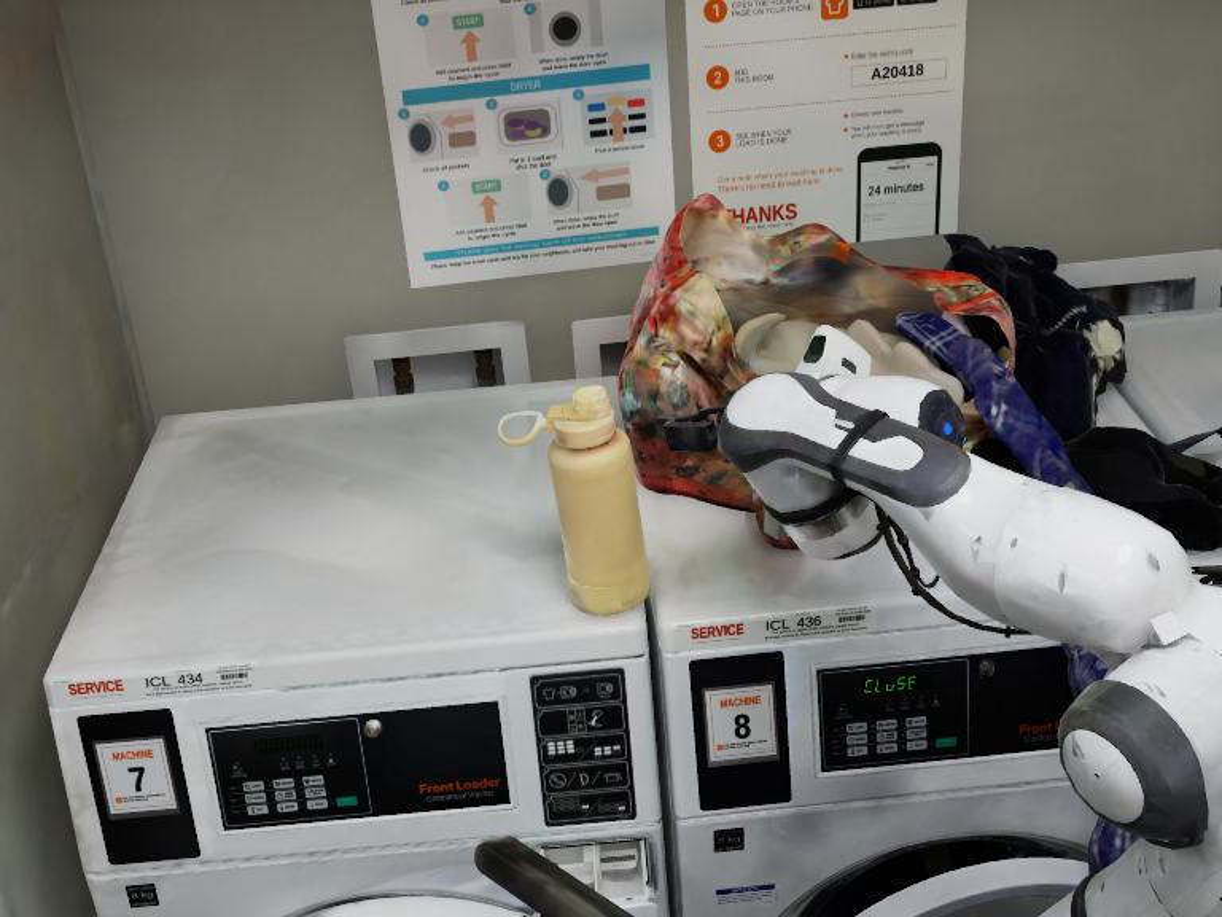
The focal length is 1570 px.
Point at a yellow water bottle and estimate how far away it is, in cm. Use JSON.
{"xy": [600, 538], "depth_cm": 172.0}
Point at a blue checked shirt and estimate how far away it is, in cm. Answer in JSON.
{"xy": [982, 382], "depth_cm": 182.6}
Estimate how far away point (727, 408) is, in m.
1.33
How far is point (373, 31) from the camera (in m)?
2.17
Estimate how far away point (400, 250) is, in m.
2.33
